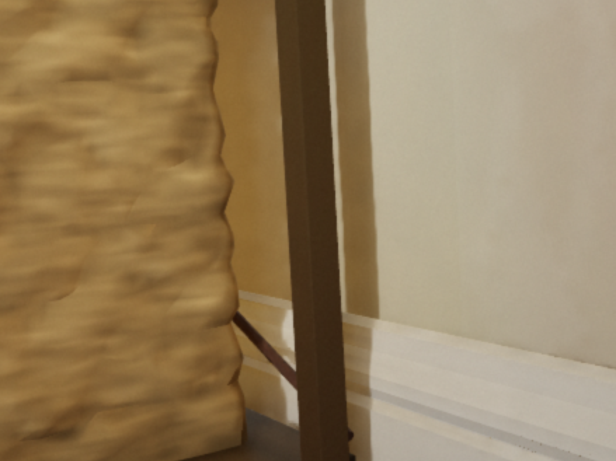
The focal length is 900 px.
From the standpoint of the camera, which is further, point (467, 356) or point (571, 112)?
point (467, 356)

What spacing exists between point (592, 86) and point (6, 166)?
0.23 metres

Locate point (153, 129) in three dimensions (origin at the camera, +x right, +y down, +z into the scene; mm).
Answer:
(-69, -45, 399)

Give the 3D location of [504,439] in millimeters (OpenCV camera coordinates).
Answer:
(75, 80, 354)

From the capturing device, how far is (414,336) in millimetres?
403

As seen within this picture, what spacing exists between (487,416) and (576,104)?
12.4cm

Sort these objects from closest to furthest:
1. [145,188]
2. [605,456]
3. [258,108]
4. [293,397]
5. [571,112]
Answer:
[605,456]
[571,112]
[145,188]
[293,397]
[258,108]

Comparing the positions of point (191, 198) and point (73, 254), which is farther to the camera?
point (191, 198)

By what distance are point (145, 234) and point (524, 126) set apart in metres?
0.17

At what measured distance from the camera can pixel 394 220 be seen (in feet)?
1.39

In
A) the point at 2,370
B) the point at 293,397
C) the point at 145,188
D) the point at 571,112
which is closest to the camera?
the point at 571,112

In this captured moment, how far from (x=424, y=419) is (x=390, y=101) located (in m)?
0.14

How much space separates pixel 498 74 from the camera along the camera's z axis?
1.188ft

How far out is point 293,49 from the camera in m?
0.37

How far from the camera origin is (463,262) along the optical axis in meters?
0.39

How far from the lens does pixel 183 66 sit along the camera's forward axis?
407 mm

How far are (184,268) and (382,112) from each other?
0.12 meters

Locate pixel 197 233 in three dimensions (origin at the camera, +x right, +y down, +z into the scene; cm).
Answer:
(-5.1, 0.1, 41.8)

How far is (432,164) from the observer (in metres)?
0.40

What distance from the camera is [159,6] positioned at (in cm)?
39.9

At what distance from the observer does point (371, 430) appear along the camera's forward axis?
423 mm

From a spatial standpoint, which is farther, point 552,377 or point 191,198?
point 191,198

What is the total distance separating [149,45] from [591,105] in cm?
19.0
